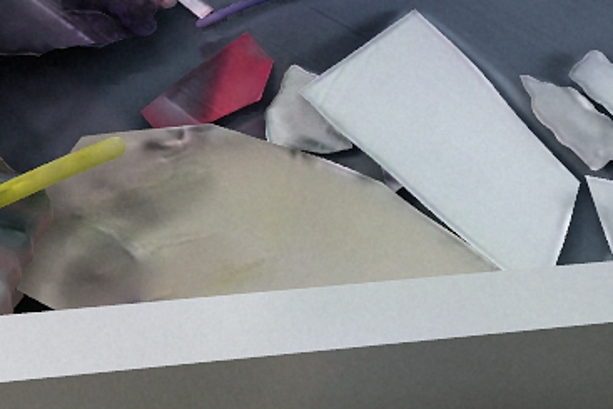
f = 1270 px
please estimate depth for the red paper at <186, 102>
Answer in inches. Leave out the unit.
30.5

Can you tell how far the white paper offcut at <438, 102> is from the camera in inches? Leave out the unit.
31.2

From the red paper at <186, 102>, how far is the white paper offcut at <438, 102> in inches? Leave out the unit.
6.1

